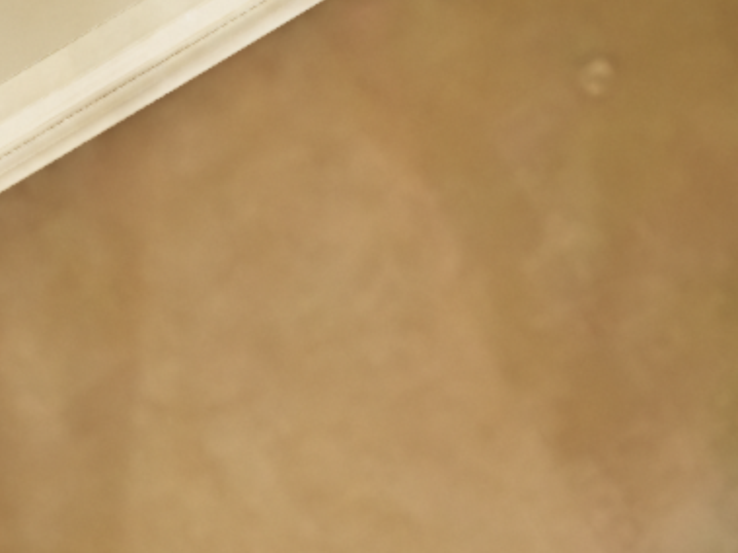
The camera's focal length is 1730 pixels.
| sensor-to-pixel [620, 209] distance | 1.22 m |
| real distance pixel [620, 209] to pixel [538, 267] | 0.07 m |
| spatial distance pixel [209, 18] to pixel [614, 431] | 0.40 m |
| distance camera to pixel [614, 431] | 1.22 m |
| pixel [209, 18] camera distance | 1.15 m |
